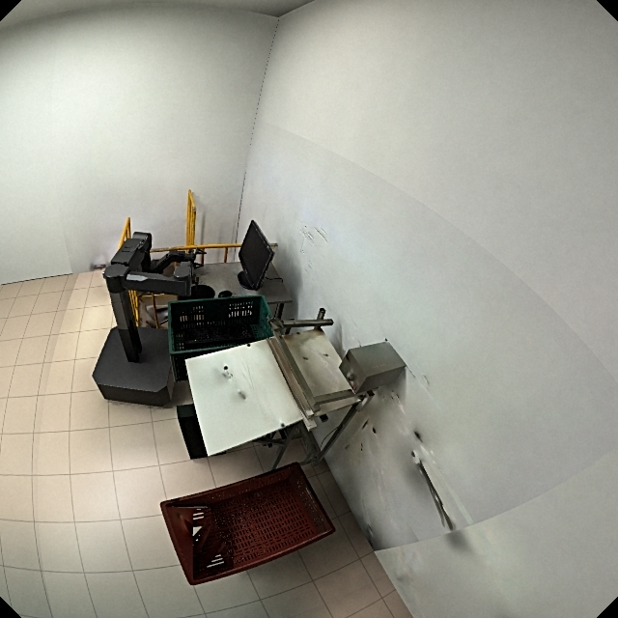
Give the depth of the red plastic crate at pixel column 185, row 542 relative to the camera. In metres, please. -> 0.85 m
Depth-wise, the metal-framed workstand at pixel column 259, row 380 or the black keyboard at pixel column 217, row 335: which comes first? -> the metal-framed workstand
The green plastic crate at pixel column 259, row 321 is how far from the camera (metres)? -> 1.90 m
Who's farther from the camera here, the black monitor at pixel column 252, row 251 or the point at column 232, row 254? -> the point at column 232, row 254
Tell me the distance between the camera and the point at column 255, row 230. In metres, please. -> 1.91 m
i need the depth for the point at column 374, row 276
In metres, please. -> 1.29 m
